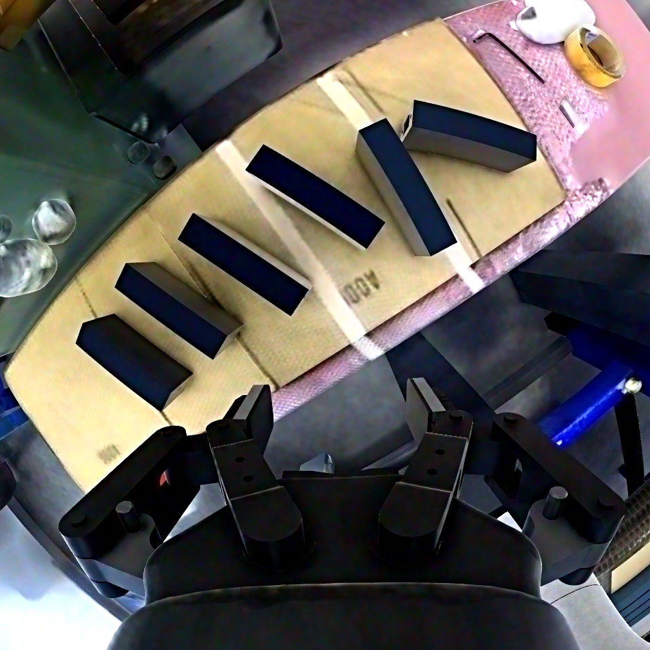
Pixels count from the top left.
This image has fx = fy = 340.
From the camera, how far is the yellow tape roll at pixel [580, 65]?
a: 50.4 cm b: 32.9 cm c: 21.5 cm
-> b
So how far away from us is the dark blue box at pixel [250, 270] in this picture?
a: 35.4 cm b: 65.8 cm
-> a
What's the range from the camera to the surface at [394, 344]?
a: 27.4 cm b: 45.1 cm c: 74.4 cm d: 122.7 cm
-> b
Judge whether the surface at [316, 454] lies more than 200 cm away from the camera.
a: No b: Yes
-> a
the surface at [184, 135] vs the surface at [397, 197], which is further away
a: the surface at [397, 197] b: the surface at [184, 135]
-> b
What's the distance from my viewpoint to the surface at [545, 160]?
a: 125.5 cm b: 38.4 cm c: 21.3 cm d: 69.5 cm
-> b
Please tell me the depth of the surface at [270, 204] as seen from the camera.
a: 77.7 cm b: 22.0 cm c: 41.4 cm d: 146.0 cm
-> c
